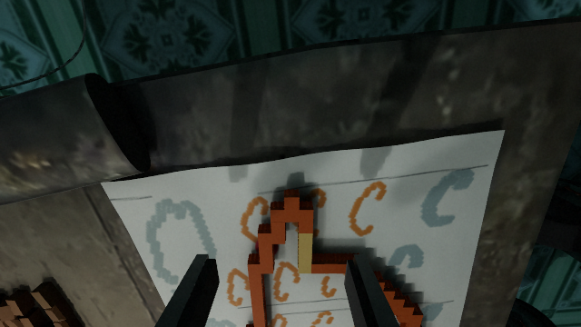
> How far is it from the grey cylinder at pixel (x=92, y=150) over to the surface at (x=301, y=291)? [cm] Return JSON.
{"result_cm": 11.6}
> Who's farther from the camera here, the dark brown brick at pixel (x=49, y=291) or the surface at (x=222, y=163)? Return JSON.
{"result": "dark brown brick at pixel (x=49, y=291)"}
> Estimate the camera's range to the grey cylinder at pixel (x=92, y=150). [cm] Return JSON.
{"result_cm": 7.9}
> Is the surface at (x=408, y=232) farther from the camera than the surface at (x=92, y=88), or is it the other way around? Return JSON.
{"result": "surface at (x=408, y=232)"}
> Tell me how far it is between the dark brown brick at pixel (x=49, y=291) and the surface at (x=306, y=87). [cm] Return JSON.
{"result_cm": 17.4}
